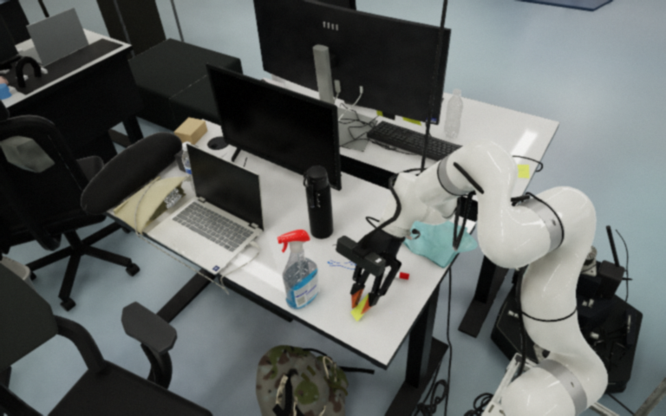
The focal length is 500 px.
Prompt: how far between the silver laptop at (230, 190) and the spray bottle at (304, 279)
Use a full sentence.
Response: The actual distance between the silver laptop at (230, 190) and the spray bottle at (304, 279) is close to 0.47 metres.

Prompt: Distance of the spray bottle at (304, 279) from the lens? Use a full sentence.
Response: From where the picture was taken, the spray bottle at (304, 279) is about 1.37 metres away.

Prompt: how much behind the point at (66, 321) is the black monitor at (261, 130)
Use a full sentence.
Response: From the camera, the black monitor at (261, 130) is more distant than the point at (66, 321) by 0.24 metres.

